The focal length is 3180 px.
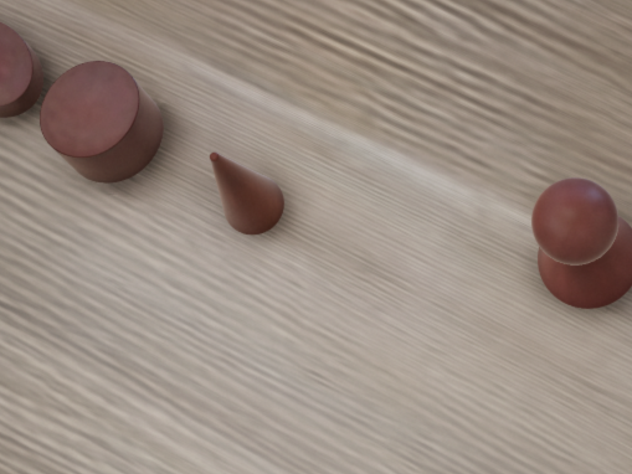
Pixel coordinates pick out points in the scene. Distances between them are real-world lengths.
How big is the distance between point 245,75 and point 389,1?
6.3cm

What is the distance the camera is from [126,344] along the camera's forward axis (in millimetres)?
1233

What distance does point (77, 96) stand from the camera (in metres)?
1.218

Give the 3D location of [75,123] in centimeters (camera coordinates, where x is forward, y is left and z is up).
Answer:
(121.5, 9.2, 4.3)

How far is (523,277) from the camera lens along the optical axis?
47.61 inches

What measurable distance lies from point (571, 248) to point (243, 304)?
0.492ft

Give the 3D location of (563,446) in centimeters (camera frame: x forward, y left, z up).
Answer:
(119.1, -9.3, -7.8)

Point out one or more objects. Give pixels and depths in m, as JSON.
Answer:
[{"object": "slender reddish-brown cone", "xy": [260, 214], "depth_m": 1.217}, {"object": "dark red short cylinder", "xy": [15, 80], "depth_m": 1.250}]

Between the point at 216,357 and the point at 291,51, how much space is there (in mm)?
125

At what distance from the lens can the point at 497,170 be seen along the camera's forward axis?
1.221m

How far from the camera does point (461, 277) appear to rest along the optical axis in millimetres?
1214

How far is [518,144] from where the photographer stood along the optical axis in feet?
4.009

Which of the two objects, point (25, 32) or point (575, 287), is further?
point (25, 32)

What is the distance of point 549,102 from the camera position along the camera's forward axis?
4.014 ft

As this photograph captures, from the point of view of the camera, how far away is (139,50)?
1.260m

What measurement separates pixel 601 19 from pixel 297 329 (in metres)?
0.168
